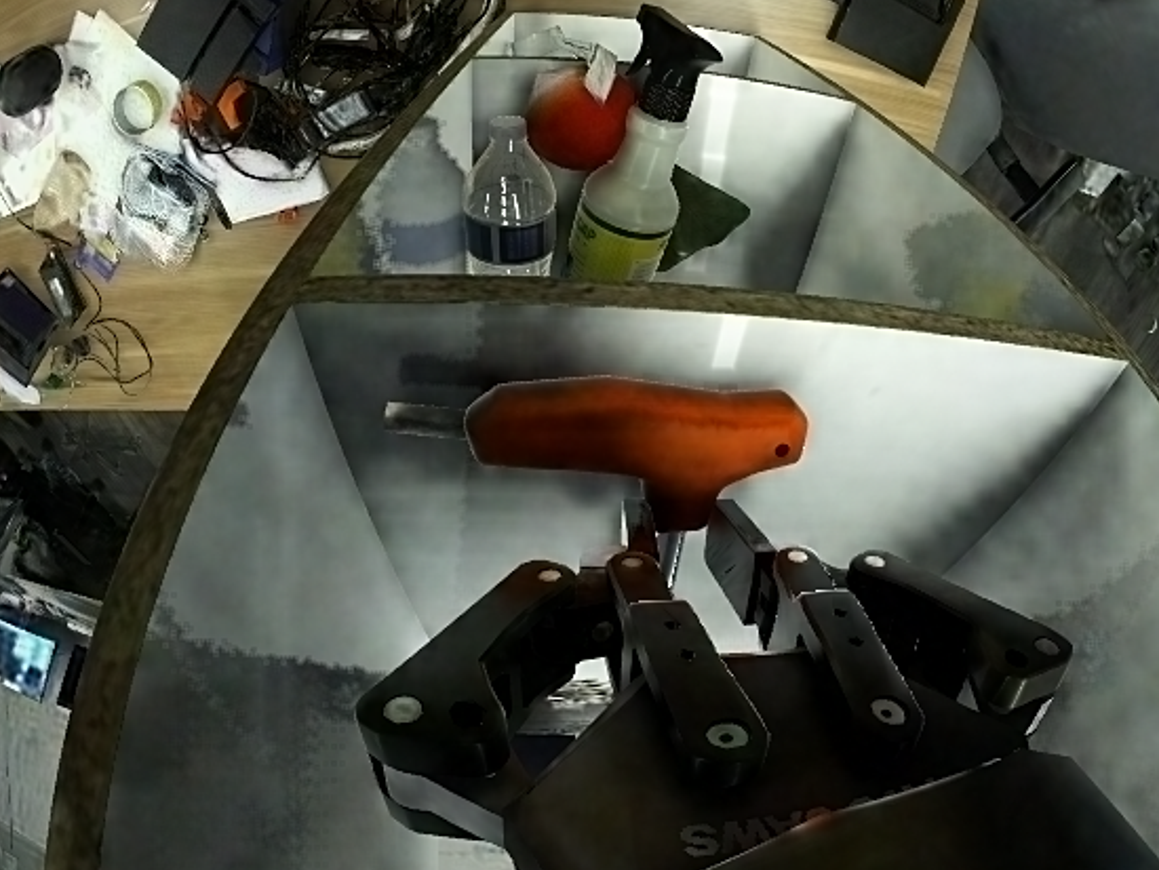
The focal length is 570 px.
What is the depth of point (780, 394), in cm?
15.1
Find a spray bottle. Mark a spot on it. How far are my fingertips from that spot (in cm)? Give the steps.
Where the fingertips would meet: at (676, 527), depth ≈ 16.9 cm
Spray bottle: at (612, 234), depth ≈ 36.1 cm
Ahead = object depth − fingertip depth = 36.1 − 16.9 = 19.2 cm
Right of the fingertips ≈ -2.0 cm
Down from the fingertips ≈ -15.1 cm
Straight-line distance = √(ahead² + right² + down²) = √(19.2² + (-2.0)² + (-15.1)²) = 24.5 cm
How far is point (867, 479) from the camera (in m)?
0.197
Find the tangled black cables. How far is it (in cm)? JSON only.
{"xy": [359, 62], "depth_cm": 55.9}
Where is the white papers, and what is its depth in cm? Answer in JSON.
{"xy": [106, 49], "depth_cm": 45.6}
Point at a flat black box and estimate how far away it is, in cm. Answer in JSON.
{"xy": [913, 34], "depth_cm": 54.4}
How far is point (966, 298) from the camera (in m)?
0.264
